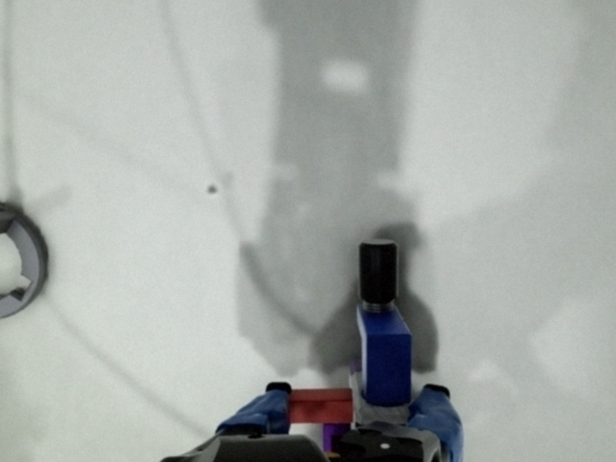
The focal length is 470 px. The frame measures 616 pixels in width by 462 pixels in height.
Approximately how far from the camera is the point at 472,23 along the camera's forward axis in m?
0.19

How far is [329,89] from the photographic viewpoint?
0.19 m

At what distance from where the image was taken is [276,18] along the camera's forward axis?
0.19m

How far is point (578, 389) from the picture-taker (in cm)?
21.2

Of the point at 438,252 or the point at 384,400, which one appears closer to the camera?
the point at 384,400

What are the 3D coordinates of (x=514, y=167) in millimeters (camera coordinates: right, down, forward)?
(88, -27, 197)

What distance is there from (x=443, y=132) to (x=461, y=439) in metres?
0.12

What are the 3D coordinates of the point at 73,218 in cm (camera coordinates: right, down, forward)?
(-10.0, -0.5, 20.5)

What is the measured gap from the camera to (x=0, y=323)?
0.698 feet

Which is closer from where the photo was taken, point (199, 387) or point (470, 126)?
point (470, 126)

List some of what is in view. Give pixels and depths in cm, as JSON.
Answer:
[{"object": "red rectangular bar", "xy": [330, 400], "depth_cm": 18.0}]

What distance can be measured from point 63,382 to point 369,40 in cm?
20.1

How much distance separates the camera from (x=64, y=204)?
204mm

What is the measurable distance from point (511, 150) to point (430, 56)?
5.2 cm

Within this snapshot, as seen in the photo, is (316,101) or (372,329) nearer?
(372,329)

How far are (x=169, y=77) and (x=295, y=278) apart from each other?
99mm

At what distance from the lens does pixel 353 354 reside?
8.32 inches

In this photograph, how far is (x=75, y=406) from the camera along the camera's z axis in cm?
21.8
